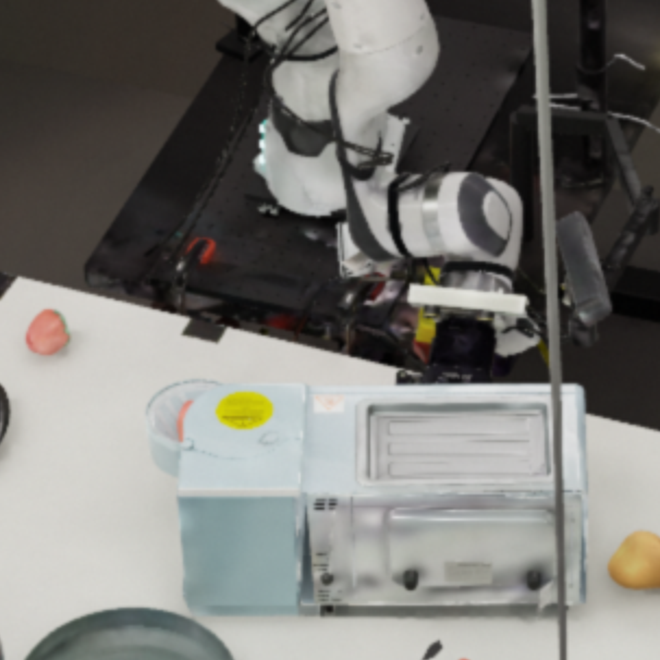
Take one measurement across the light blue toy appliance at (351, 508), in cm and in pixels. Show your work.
True size ≈ 24.8 cm
Endpoints: (351, 385), (351, 605)
Size in the image = 605 − 385 = 220 px
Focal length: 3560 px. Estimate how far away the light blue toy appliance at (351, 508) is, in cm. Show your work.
Depth = focal length × true size ÷ size in the image = 3560 × 24.8 ÷ 220 = 401.3 cm
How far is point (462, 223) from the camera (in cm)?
409.4
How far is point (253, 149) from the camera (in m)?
4.685
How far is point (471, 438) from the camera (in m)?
3.982
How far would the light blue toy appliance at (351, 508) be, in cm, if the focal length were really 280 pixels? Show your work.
Depth = focal length × true size ÷ size in the image = 280 × 24.8 ÷ 220 = 31.6 cm
